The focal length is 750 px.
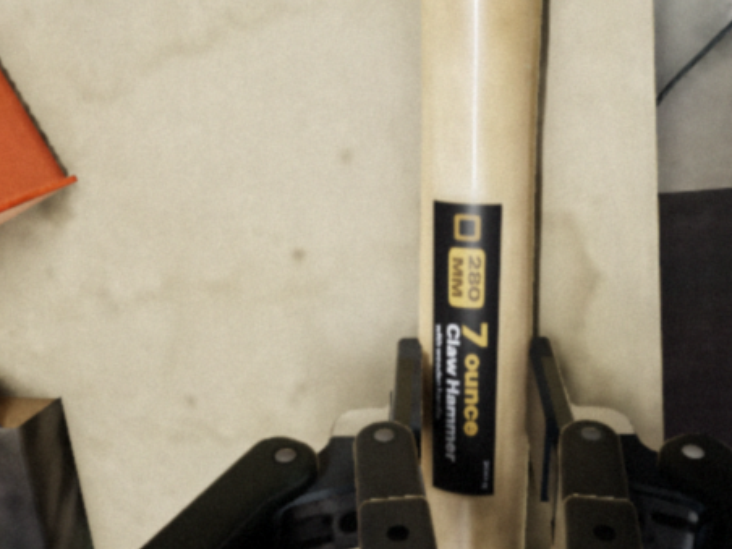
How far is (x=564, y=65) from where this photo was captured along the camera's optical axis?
0.170 m

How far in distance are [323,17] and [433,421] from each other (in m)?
0.101

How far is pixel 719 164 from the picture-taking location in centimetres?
102.3

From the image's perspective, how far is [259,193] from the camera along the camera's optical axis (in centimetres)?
20.0

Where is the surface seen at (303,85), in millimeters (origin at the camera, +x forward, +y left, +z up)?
(188, 14, 47)

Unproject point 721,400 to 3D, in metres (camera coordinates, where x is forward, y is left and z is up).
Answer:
(1.130, -0.557, -0.196)

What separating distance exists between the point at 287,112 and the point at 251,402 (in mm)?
84

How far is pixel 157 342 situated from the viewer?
0.222 meters

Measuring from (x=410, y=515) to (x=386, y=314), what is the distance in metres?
0.084

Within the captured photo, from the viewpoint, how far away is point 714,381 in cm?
112.3

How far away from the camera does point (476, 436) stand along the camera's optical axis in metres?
0.180

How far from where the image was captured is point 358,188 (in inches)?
7.57

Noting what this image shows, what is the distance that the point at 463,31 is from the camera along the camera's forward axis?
0.152m

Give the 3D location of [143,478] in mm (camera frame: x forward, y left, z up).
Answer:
(240, 67, -62)

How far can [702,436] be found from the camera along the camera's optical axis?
14.1 cm
